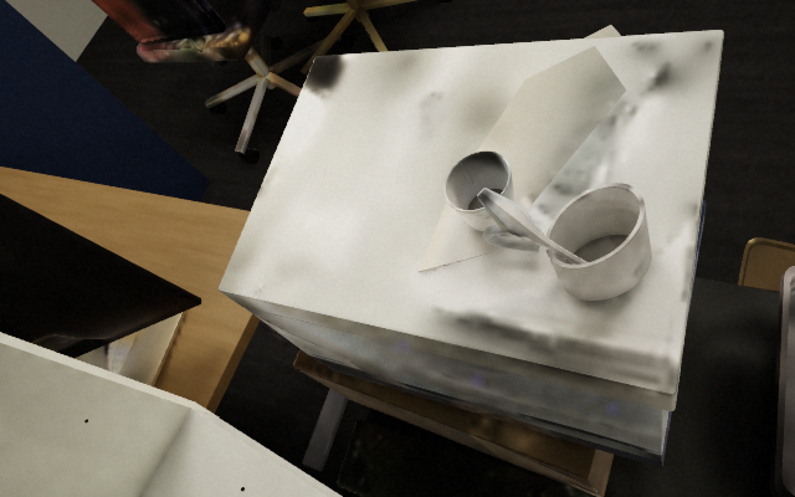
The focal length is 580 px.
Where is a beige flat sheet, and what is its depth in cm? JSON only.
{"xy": [527, 139], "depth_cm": 57.9}
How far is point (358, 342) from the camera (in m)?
0.660
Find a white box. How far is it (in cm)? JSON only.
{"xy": [642, 431], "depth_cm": 55.5}
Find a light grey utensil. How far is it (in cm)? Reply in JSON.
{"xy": [504, 210], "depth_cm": 43.5}
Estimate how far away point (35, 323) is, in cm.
76.6
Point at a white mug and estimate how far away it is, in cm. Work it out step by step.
Location: (620, 200)
Edges: (583, 192), (618, 295)
Apparent size = √((618 − 583)² + (295 − 192)²) = 109 px
Real size ≈ 9.2 cm
Depth = focal length × real size / apparent size = 580 × 9.2 / 109 = 49.0 cm
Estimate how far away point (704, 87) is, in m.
0.522
